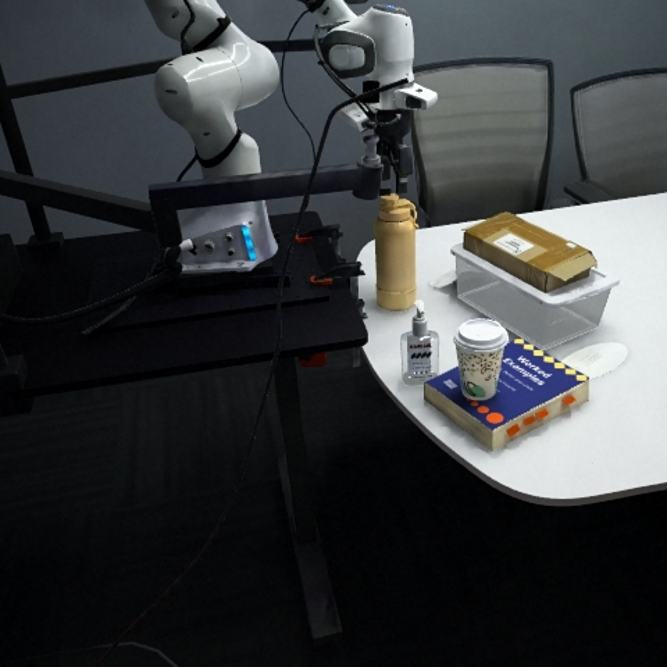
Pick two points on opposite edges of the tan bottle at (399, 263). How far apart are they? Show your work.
Real size ~ 8.8 cm
Edge pixels: (375, 264), (415, 263)
Size in the image = sqrt((415 - 375)**2 + (264 - 263)**2) = 40 px
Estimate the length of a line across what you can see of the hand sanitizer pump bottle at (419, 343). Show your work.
Real size ~ 7.1 cm
Edge pixels: (400, 343), (438, 343)
Size in the image = 438 - 400 = 38 px
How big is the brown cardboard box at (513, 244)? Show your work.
Real size ~ 27.1 cm
Edge pixels: (474, 225), (581, 279)
Size in the image = sqrt((581 - 474)**2 + (279 - 225)**2) = 120 px
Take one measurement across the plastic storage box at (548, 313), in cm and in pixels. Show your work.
Real size ~ 32.1 cm
Edge pixels: (457, 295), (598, 323)
Size in the image = sqrt((598 - 457)**2 + (323 - 295)**2) = 144 px
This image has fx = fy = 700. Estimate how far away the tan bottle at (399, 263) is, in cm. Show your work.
Distance from the camera = focal length * real size / size in the image = 700 * 8.8 / 40 = 154.0 cm
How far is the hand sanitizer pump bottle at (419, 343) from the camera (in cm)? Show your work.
Distance from the camera = focal length * real size / size in the image = 700 * 7.1 / 38 = 130.8 cm
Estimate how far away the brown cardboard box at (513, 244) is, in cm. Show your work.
Distance from the camera = focal length * real size / size in the image = 700 * 27.1 / 120 = 158.1 cm
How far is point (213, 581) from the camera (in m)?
1.86
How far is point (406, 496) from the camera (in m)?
2.11
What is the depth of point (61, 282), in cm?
143.9
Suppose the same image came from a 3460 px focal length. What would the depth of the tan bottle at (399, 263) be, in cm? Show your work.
Distance from the camera = focal length * real size / size in the image = 3460 * 8.8 / 40 = 761.2 cm
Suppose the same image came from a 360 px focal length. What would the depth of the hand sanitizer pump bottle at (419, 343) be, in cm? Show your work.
Distance from the camera = focal length * real size / size in the image = 360 * 7.1 / 38 = 67.3 cm
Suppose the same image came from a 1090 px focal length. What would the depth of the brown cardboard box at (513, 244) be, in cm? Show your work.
Distance from the camera = focal length * real size / size in the image = 1090 * 27.1 / 120 = 246.2 cm
